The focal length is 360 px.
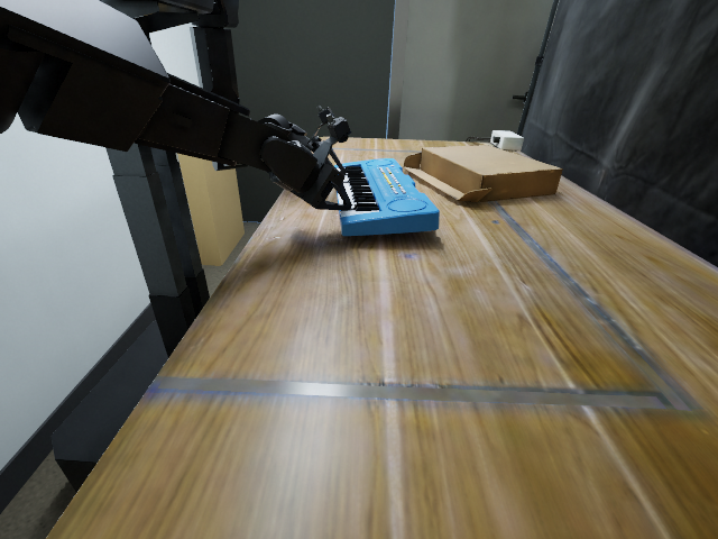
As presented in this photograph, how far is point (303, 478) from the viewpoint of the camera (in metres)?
0.259

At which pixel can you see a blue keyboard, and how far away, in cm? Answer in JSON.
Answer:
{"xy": [377, 200], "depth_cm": 64.8}

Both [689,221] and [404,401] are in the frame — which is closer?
[404,401]

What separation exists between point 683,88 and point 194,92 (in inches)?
33.58

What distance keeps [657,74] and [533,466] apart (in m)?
0.896

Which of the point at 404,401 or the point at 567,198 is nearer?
the point at 404,401

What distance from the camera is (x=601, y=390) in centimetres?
33.8

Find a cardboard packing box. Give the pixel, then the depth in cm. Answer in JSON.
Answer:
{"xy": [504, 175], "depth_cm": 77.7}

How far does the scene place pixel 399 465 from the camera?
27.0 cm

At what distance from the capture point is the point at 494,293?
0.477m

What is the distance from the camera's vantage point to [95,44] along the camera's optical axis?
276 mm

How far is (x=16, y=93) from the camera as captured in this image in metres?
0.270

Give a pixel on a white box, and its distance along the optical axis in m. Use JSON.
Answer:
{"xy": [515, 142], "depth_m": 1.261}

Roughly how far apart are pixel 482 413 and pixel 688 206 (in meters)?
0.645

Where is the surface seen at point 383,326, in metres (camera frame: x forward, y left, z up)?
(0.412, -0.027, -0.065)

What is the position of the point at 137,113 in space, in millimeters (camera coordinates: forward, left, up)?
(336, 206, 145)

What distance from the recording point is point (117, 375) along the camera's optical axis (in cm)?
114.0

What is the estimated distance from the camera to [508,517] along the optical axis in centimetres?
24.1

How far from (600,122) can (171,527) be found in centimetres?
119.3

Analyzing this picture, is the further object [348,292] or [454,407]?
[348,292]
